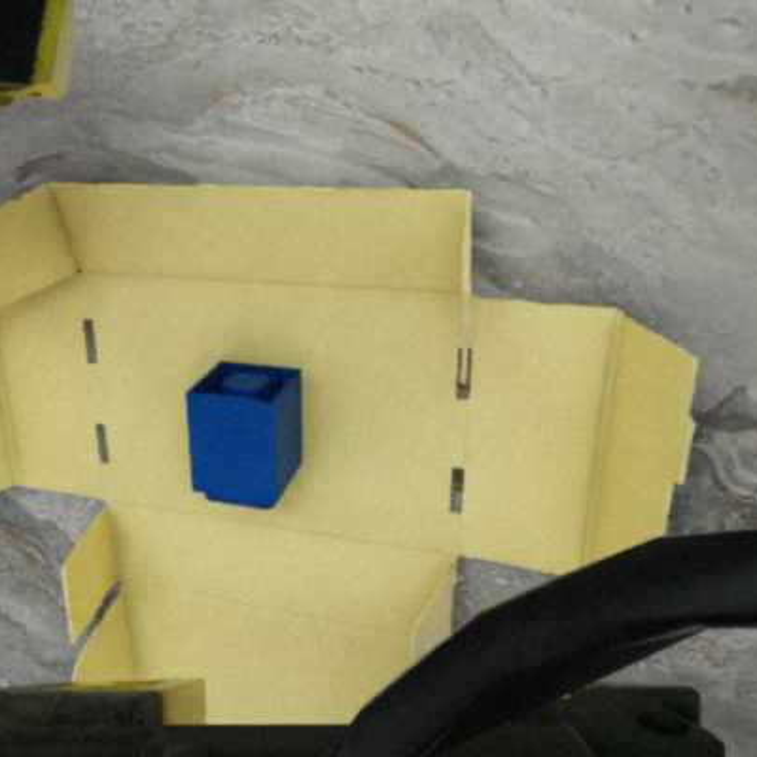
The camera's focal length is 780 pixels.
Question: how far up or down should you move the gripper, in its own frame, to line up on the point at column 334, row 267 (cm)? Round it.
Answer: up by 10

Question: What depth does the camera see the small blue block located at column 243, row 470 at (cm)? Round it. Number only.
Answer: 27

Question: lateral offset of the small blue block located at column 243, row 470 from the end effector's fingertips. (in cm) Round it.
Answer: left by 2

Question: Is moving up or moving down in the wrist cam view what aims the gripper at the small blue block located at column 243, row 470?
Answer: up

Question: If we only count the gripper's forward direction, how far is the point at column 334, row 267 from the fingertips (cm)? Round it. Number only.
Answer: 10

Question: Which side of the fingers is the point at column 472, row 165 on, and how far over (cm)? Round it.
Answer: right by 5

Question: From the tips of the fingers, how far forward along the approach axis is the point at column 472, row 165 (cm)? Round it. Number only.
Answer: 8

